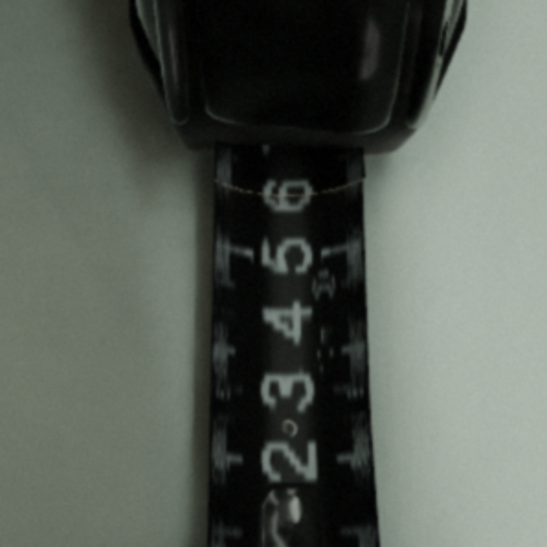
Query: Find the distance between point (4,413) and point (384,533). Answer in cm.
Result: 6.0 centimetres
Query: Camera distance of point (384,533)? Answer in cm.
Result: 11.1 centimetres
Query: distance from point (87,443) to point (50,151)? Answer in cm.
Result: 4.9 centimetres
Query: Give the depth of point (318,175) relative to the camera. Answer in cm.
Result: 11.6 centimetres
Query: distance point (309,338) and point (318,175)
Answer in cm.
Result: 2.5 centimetres
